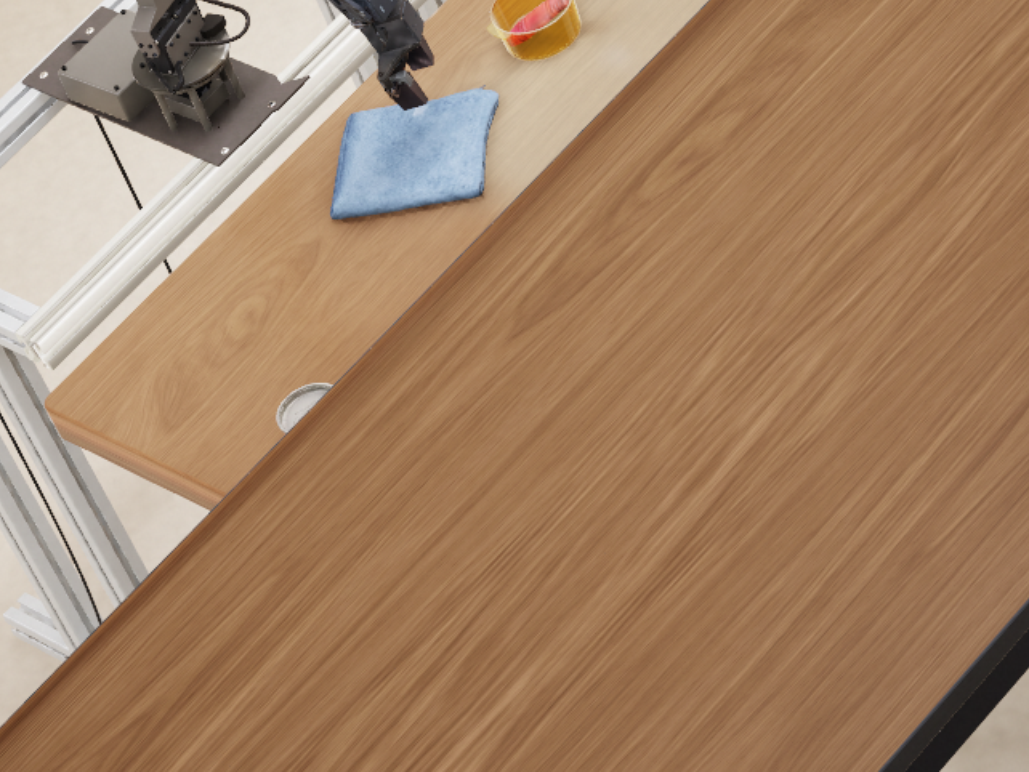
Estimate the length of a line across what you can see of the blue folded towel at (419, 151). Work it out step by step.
True size ≈ 15.1 cm
Endpoints: (338, 165), (487, 140)
Size in pixels = √((487 − 338)² + (165 − 140)²) = 151 px
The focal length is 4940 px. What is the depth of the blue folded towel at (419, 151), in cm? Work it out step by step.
Depth = focal length × true size ÷ size in pixels = 4940 × 15.1 ÷ 151 = 494.0 cm
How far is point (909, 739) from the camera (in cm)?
392.3
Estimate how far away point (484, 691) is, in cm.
410.6
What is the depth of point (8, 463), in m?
5.14
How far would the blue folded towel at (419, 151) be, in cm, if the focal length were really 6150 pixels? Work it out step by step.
Depth = focal length × true size ÷ size in pixels = 6150 × 15.1 ÷ 151 = 615.0 cm
